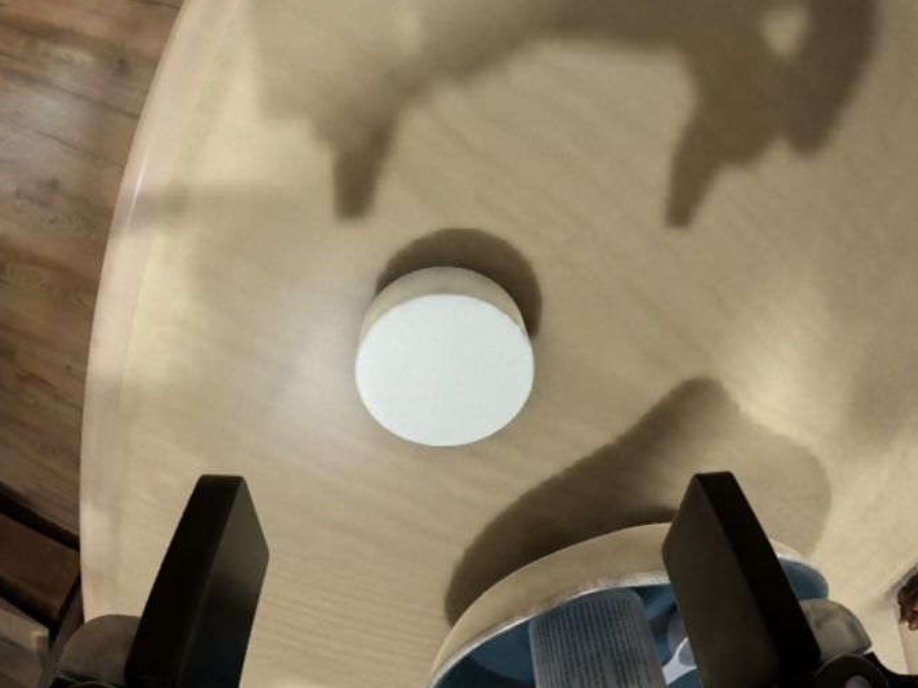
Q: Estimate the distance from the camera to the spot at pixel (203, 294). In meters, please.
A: Approximately 0.13m.
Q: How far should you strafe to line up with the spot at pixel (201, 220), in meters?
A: Left: 0.06m.
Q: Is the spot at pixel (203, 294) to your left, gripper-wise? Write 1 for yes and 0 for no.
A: 1
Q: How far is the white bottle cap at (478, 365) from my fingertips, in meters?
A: Approximately 0.04m.
